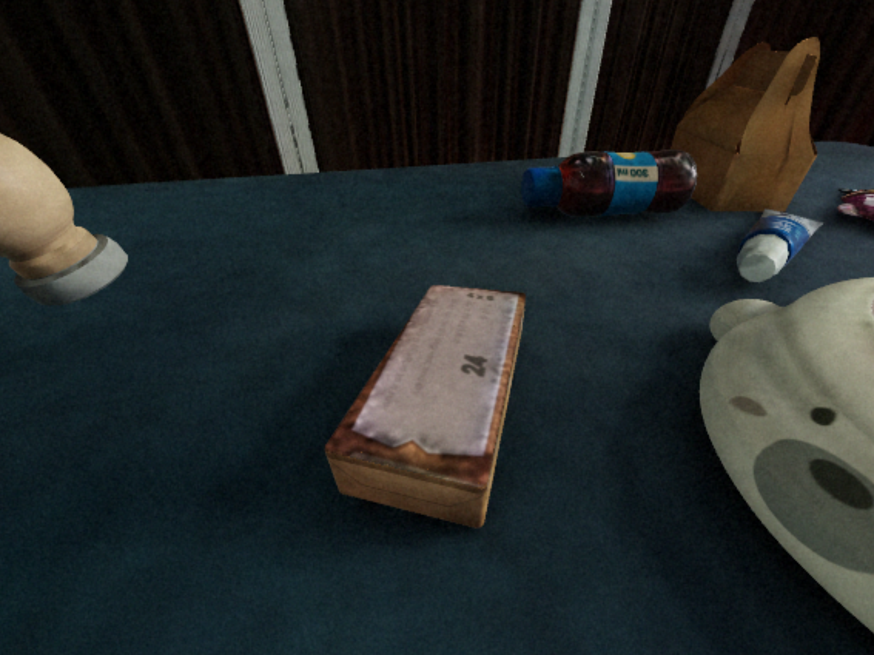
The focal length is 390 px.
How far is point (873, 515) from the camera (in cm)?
11.2
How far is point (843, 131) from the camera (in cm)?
93.3
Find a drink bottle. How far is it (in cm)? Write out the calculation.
Pixel: (620, 188)
Opposite edges: (562, 184), (696, 182)
Size in the image = sqrt((696 - 562)^2 + (184 - 182)^2) = 134 px
Real size: about 12.6 cm
Depth = focal length * real size / size in the image = 390 * 12.6 / 134 = 36.7 cm
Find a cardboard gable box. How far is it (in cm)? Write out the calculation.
Pixel: (726, 137)
Opposite edges: (741, 211), (746, 51)
Size in the image = sqrt((746 - 741)^2 + (211 - 51)^2) = 160 px
Real size: about 16.5 cm
Depth = focal length * real size / size in the image = 390 * 16.5 / 160 = 40.2 cm
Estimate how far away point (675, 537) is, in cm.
13.6
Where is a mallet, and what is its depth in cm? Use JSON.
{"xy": [2, 196], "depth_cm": 11.6}
